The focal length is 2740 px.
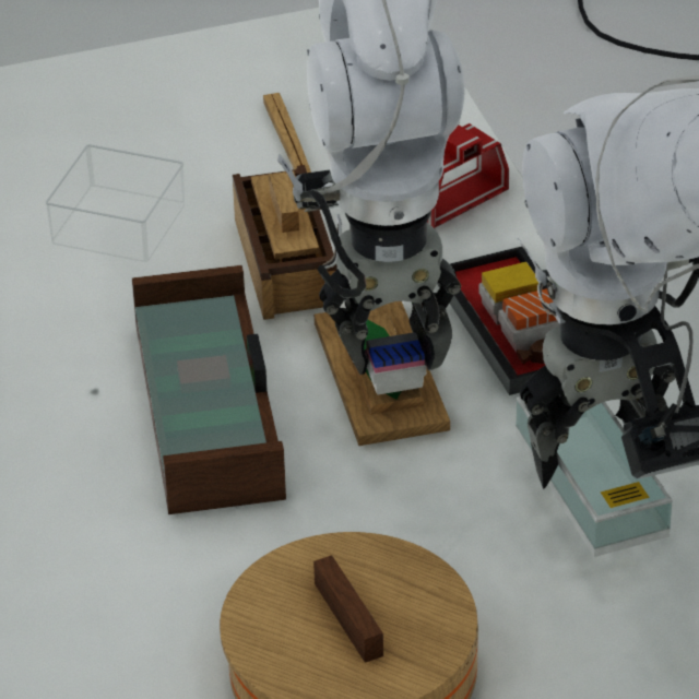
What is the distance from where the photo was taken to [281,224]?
2.205 metres

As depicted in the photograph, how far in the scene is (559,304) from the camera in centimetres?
185.7

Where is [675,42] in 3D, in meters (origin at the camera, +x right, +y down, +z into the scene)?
(0.446, -0.421, 3.755)

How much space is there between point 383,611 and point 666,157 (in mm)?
420

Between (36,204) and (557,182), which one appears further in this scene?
(36,204)

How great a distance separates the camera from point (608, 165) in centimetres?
170.4

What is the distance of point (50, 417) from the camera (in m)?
2.116

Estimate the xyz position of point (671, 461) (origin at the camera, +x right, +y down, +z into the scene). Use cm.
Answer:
(21.4, 7.4, 182.5)

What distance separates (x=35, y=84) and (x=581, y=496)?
0.788m

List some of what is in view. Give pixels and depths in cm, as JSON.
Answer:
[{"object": "rice", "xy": [411, 377], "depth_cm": 208.0}, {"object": "tub lid", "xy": [380, 637], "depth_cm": 183.3}, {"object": "chopsticks", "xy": [279, 114], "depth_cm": 241.5}, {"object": "mackerel", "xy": [399, 352], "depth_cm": 207.2}, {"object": "clear box", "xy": [129, 215], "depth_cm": 231.5}]

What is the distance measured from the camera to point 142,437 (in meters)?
2.096

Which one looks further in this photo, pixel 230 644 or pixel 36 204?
pixel 36 204

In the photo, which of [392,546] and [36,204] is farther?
[36,204]

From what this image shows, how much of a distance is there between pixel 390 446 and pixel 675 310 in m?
1.274

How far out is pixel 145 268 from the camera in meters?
2.261

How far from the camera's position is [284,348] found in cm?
217.6

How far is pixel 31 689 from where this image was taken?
1893 millimetres

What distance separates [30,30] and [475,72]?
621 millimetres
